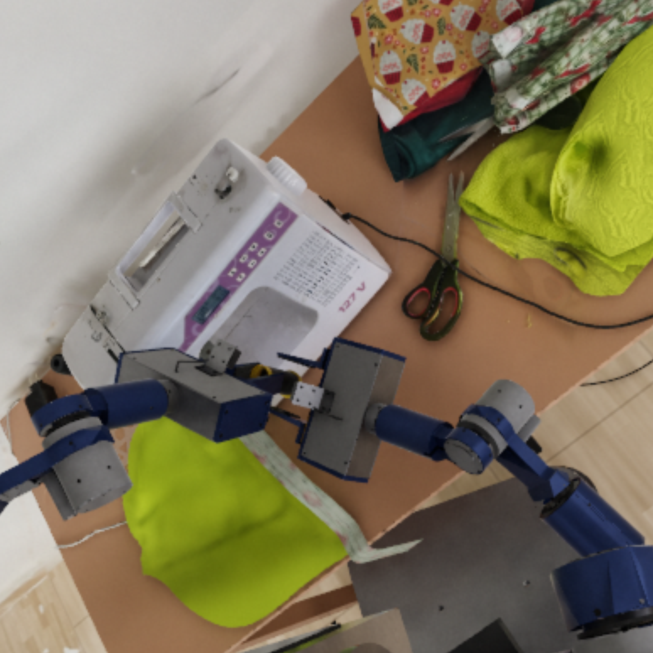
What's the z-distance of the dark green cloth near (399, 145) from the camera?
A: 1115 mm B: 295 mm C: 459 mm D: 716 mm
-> A
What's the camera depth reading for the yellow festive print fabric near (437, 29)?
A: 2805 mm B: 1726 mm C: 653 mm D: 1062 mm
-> D
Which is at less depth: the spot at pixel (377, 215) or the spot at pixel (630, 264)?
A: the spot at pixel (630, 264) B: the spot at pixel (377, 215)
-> A
